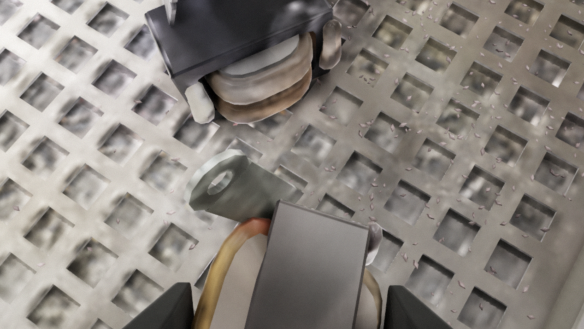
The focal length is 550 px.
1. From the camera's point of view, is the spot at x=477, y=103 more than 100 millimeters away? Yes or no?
Yes.
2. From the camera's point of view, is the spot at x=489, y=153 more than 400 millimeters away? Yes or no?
No.
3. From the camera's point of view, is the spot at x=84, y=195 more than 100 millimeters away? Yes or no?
Yes.
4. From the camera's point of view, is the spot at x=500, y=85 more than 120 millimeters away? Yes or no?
Yes.
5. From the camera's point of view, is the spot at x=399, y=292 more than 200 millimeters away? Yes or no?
No.
